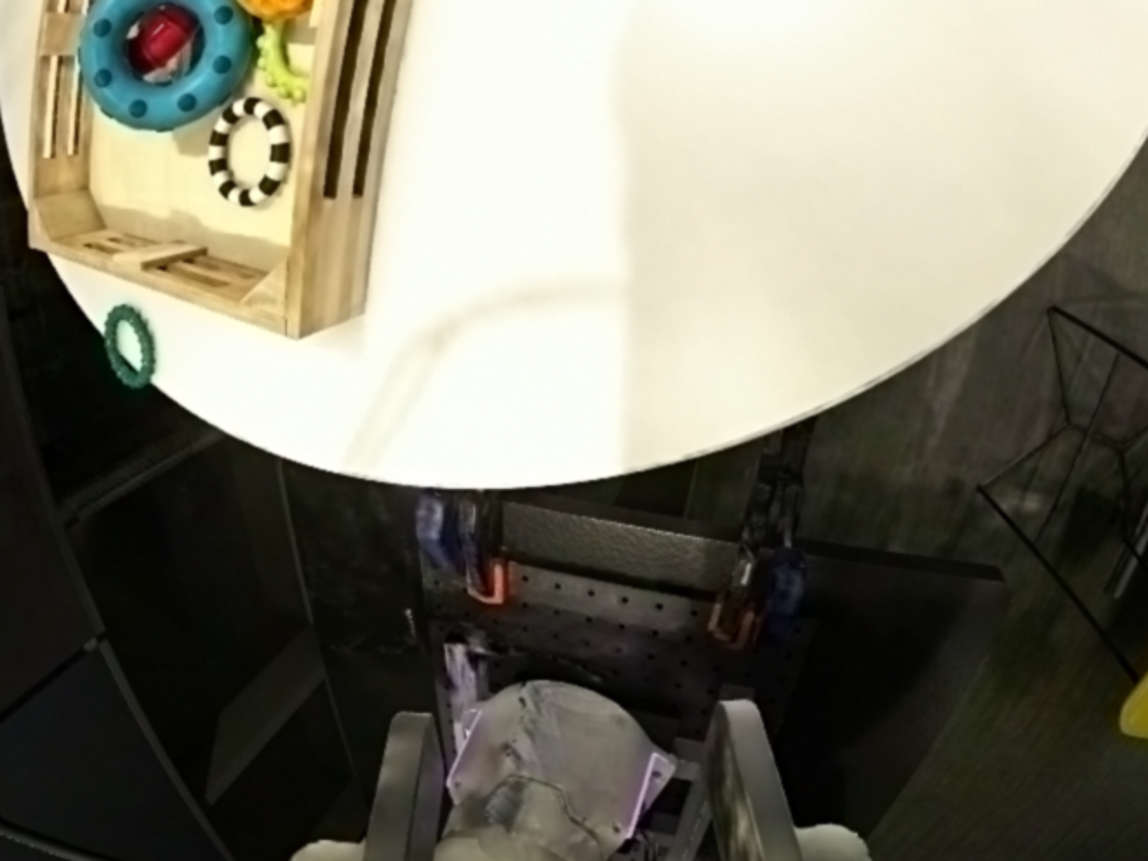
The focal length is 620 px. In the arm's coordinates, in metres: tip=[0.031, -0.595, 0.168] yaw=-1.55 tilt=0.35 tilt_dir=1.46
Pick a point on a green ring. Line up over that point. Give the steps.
Green ring: at (129, 313)
Going straight down, the gripper lands at: (698, 406)
Gap right in the picture ≈ -0.381 m
Gap up in the picture ≈ 0.024 m
Picture right, in the arm's axes = (cos(yaw), sin(yaw)) = (cos(-1.55), sin(-1.55)) = (0.021, -1.000)
Picture up, in the arm's axes = (-sin(yaw), cos(yaw)) = (1.000, 0.021)
Move = gap right × picture right + gap up × picture up = -0.381 × (0.021, -1.000) + 0.024 × (1.000, 0.021) = (0.016, 0.382) m
New position = tip + move = (0.031, -0.595) + (0.016, 0.382) = (0.047, -0.213) m
Length of the move = √(0.016² + 0.382²) = 0.382 m
Lined up before the move (within 0.02 m)? 0.382 ≥ 0.02, so no
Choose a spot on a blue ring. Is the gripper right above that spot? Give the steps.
Blue ring: at (226, 33)
Going straight down, the gripper lands at: (698, 406)
Gap right in the picture ≈ -0.234 m
Gap up in the picture ≈ 0.184 m
Picture right, in the arm's axes = (cos(yaw), sin(yaw)) = (cos(-1.55), sin(-1.55)) = (0.021, -1.000)
Picture up, in the arm's axes = (-sin(yaw), cos(yaw)) = (1.000, 0.021)
Move = gap right × picture right + gap up × picture up = -0.234 × (0.021, -1.000) + 0.184 × (1.000, 0.021) = (0.179, 0.238) m
New position = tip + move = (0.031, -0.595) + (0.179, 0.238) = (0.210, -0.357) m
Length of the move = √(0.179² + 0.238²) = 0.298 m
Lined up (within 0.02 m)? 0.298 ≥ 0.02, so no
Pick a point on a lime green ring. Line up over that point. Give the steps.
Lime green ring: at (277, 61)
Going straight down, the gripper lands at: (698, 406)
Gap right in the picture ≈ -0.213 m
Gap up in the picture ≈ 0.164 m
Picture right, in the arm's axes = (cos(yaw), sin(yaw)) = (cos(-1.55), sin(-1.55)) = (0.021, -1.000)
Picture up, in the arm's axes = (-sin(yaw), cos(yaw)) = (1.000, 0.021)
Move = gap right × picture right + gap up × picture up = -0.213 × (0.021, -1.000) + 0.164 × (1.000, 0.021) = (0.160, 0.216) m
New position = tip + move = (0.031, -0.595) + (0.160, 0.216) = (0.191, -0.379) m
Length of the move = √(0.160² + 0.216²) = 0.269 m
Lined up before the move (within 0.02 m)? 0.269 ≥ 0.02, so no
